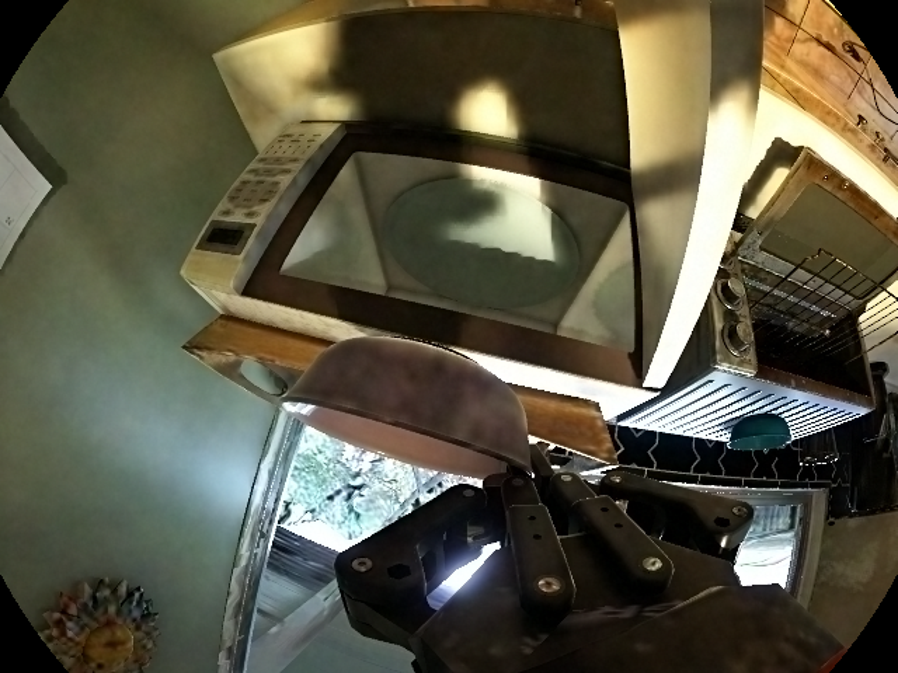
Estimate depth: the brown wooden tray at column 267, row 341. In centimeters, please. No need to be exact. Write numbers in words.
Thirty-five centimetres

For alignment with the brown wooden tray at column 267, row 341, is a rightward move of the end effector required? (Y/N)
N

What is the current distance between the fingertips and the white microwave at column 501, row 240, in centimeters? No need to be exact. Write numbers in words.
Forty centimetres

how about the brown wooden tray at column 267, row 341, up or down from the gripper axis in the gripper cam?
Up

